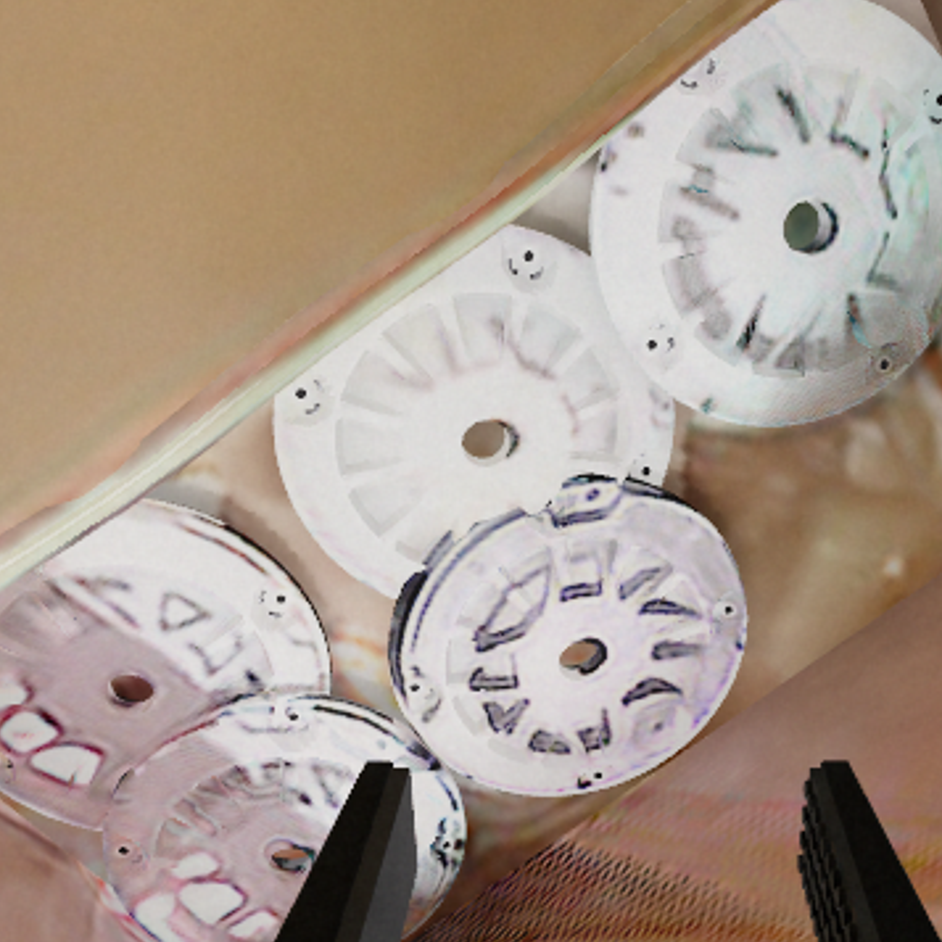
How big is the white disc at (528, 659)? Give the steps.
Physical size ≈ 13.9 cm
Opposite edges: (404, 714), (738, 567)
Size in pixels = √((738 − 404)² + (714 − 567)²) = 365 px
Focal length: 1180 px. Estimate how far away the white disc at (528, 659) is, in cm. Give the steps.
Distance from the camera = focal length × physical size / size in pixels = 1180 × 13.9 / 365 = 44.9 cm
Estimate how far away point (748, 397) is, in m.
0.415
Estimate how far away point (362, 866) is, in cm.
16.6
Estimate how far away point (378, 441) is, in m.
0.399
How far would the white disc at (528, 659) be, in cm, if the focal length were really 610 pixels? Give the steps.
Distance from the camera = focal length × physical size / size in pixels = 610 × 13.9 / 365 = 23.2 cm
